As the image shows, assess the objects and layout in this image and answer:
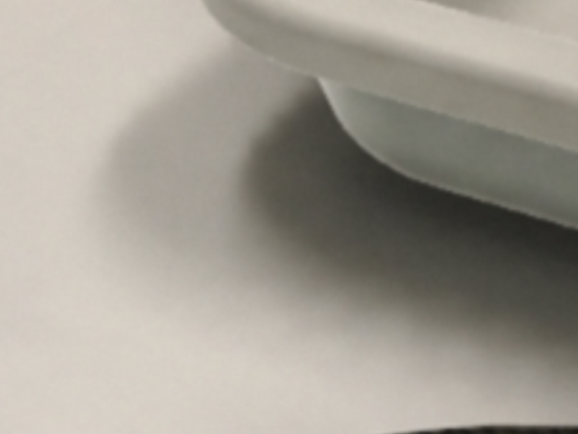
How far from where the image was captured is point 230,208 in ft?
1.705

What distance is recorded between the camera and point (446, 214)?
516mm

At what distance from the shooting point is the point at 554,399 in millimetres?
484

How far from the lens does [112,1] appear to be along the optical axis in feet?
1.844

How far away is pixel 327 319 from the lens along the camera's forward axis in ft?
1.637

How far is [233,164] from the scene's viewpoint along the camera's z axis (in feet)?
1.732

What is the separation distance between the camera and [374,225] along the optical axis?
51.5 cm
